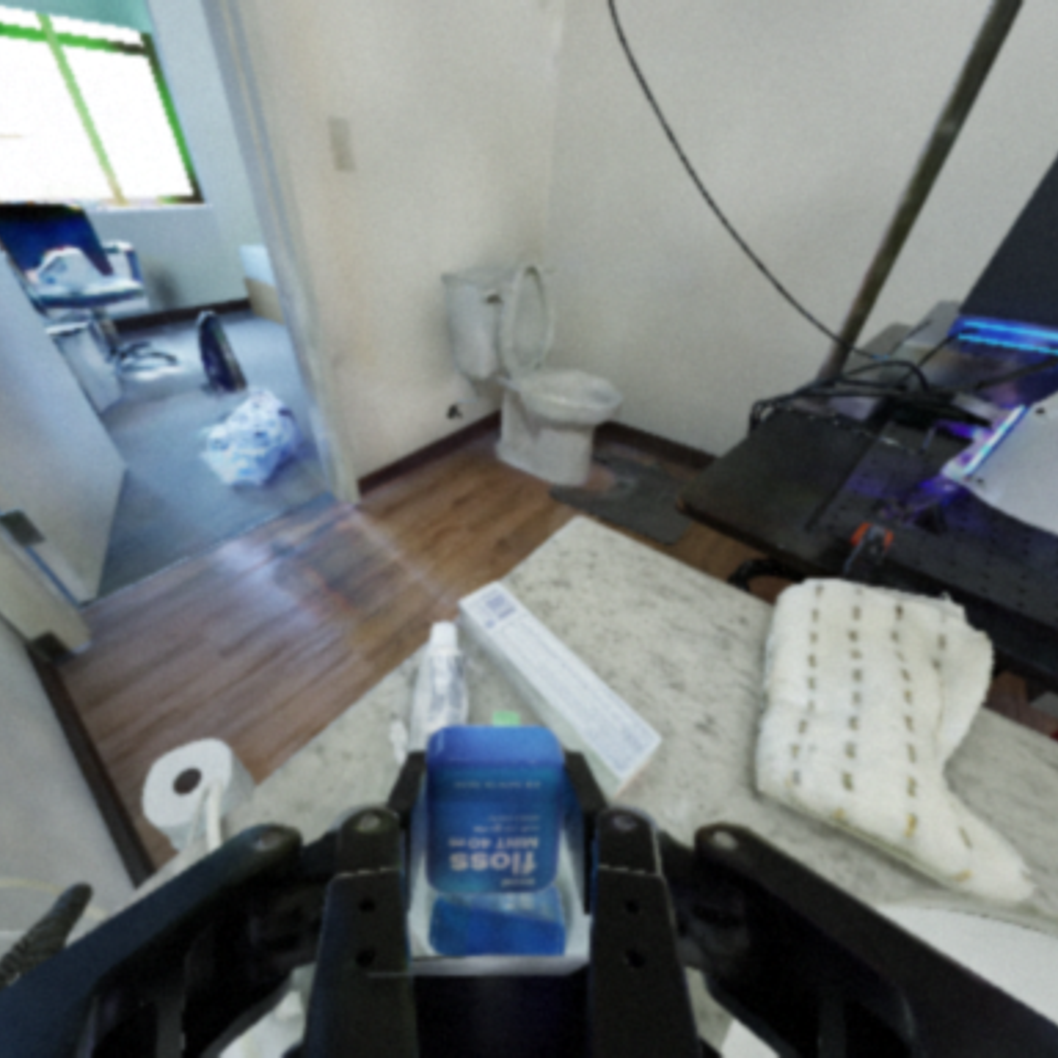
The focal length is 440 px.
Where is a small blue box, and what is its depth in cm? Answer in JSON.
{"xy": [478, 778], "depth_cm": 12.3}
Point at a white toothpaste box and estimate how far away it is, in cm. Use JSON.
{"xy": [585, 706], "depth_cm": 24.5}
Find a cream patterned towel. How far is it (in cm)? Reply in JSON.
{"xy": [822, 745], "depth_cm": 22.7}
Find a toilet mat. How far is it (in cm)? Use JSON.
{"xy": [659, 516], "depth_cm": 181.8}
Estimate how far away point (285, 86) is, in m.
1.098
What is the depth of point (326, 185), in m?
1.264
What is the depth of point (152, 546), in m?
1.622
